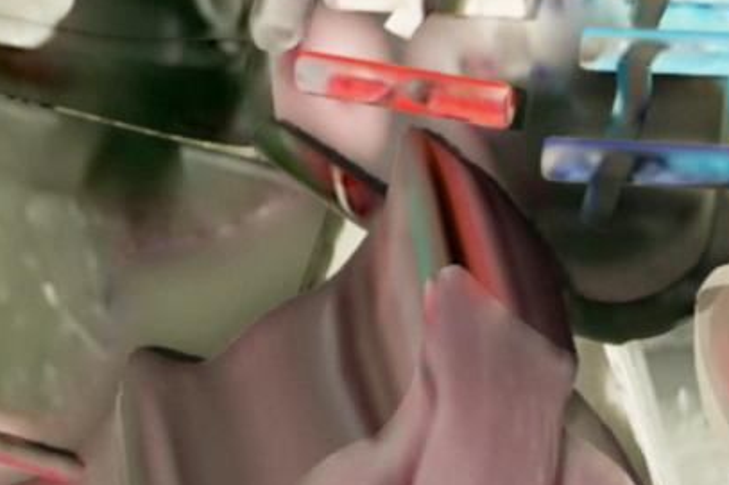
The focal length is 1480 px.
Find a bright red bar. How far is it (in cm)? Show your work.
Location: (335, 79)
Edges: (294, 71), (513, 107)
Apparent span = √((513 − 294)² + (107 − 71)²) = 222 px
Actual span ≈ 6.1 cm
Distance = focal length × actual span / apparent span = 1480 × 6.1 / 222 = 40.7 cm
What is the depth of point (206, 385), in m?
0.38
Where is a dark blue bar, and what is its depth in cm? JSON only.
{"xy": [572, 160], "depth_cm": 37.0}
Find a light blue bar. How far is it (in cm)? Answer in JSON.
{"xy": [704, 43], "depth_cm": 36.9}
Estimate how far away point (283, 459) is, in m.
0.35
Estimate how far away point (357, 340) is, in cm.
36.8
